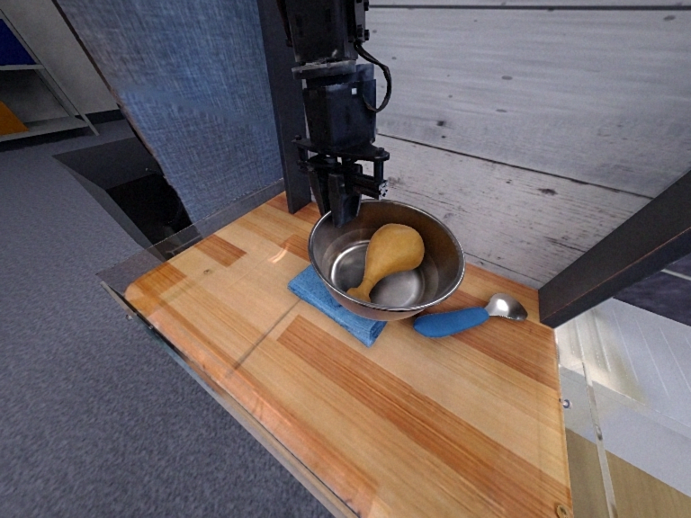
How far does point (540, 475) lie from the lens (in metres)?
0.134

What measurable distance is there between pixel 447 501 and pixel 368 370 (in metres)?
0.083

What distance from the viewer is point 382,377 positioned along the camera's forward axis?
6.66 inches

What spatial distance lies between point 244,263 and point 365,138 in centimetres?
19.0

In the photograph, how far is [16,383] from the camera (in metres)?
0.651

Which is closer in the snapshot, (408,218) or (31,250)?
(408,218)

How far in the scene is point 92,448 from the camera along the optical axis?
55.9 centimetres

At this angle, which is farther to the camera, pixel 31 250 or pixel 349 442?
pixel 31 250

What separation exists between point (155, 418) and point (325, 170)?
2.911 feet

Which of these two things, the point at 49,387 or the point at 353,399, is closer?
the point at 353,399

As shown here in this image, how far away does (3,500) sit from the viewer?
0.493m

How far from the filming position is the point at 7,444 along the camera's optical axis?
1.828 ft

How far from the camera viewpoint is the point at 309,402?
15.6 cm

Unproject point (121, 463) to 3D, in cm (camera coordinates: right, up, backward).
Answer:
(-59.0, -54.0, -54.2)

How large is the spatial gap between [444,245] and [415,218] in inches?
1.53

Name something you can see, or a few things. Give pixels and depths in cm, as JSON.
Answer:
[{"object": "spoon", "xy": [468, 315], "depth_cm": 20.1}, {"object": "drumstick", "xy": [390, 248], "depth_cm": 17.6}]

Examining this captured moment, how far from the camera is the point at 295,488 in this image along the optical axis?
0.525 m

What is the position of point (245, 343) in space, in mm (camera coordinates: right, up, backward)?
(-89, -76, -183)
